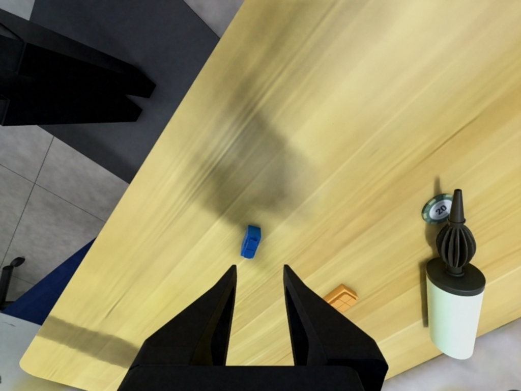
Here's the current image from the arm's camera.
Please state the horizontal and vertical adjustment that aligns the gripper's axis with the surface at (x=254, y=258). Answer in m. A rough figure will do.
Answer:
The alignment correction needed for the surface at (x=254, y=258) in the end effector's frame is 0.01 metres left and 0.06 metres down.
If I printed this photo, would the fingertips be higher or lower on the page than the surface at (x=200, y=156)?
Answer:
The fingertips are lower in the photo.
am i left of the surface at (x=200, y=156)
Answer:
nope
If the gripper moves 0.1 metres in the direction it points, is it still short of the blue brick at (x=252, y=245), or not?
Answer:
nope
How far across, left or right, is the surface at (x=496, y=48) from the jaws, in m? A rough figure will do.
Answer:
The side-to-side move that centers the gripper on the surface at (x=496, y=48) is 0.20 metres right.
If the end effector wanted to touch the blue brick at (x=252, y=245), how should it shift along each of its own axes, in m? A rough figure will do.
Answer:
The hand-frame displacement from the fingertips to the blue brick at (x=252, y=245) is 0.01 metres left, 0.02 metres down and 0.06 metres forward.
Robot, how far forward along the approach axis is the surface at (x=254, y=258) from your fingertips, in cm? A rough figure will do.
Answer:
The approach-axis offset between the TCP and the surface at (x=254, y=258) is 8 centimetres.
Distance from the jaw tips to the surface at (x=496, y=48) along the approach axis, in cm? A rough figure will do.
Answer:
The gripper's remaining advance to be level with the surface at (x=496, y=48) is 8 centimetres.
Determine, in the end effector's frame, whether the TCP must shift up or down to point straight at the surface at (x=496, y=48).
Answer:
In the gripper's own frame, pointing straight at the surface at (x=496, y=48) requires the gripper to move up.
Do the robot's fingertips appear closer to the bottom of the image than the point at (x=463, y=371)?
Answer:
Nope.
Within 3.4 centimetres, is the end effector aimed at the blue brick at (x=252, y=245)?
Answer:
yep
